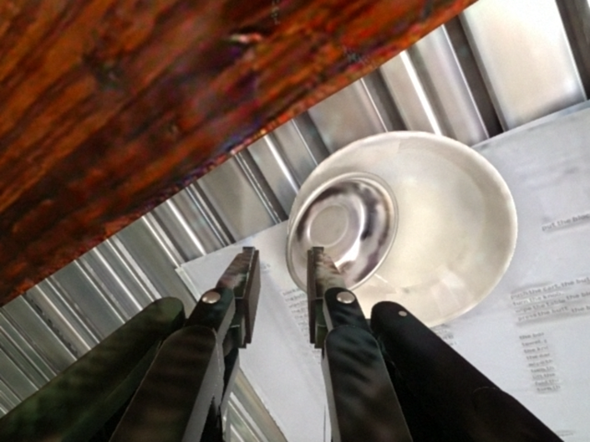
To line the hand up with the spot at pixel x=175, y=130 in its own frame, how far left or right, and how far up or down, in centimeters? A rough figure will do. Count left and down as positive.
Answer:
6, -5
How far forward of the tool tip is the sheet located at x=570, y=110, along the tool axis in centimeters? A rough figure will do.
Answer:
3
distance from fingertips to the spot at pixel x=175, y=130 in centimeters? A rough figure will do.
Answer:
11
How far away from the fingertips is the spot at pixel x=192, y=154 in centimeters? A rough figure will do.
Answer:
10
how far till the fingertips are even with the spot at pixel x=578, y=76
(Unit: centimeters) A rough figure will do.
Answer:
3
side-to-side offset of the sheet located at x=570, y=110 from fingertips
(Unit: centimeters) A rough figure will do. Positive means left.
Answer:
-13
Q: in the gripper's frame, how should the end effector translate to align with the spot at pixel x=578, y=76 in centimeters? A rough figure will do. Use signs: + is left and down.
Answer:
-13, -7
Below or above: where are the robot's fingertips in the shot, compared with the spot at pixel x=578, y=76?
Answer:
below
